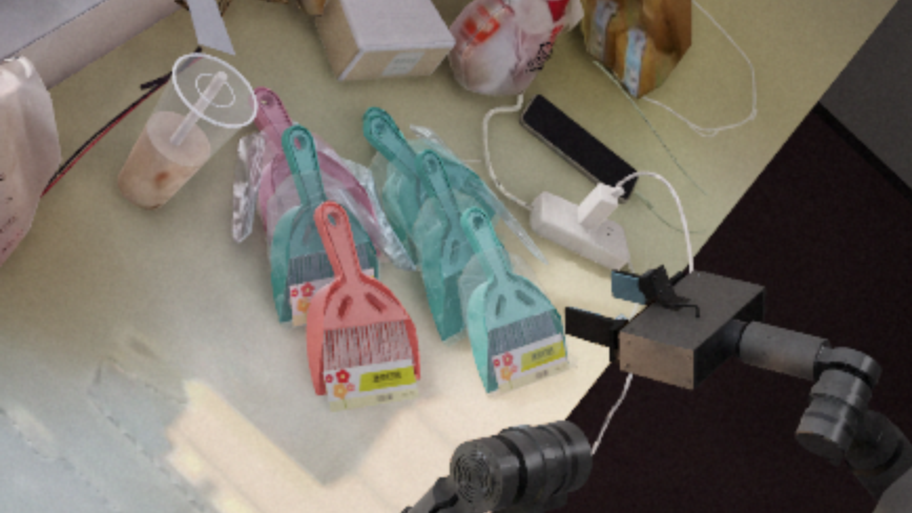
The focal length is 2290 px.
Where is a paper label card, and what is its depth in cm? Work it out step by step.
Location: (381, 383)
Endpoints: (367, 366), (374, 405)
Apparent size = √((374 − 367)² + (405 − 366)²) = 40 px
Physical size ≈ 3.9 cm
Distance = focal length × physical size / apparent size = 2290 × 3.9 / 40 = 223.3 cm
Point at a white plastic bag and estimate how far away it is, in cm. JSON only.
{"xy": [520, 38], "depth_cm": 268.6}
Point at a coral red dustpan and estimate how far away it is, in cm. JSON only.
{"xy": [312, 322], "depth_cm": 223.3}
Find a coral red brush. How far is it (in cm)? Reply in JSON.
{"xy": [347, 289], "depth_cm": 226.4}
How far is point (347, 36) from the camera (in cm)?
253.9
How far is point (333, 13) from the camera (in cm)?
256.6
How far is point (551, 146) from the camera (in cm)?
270.7
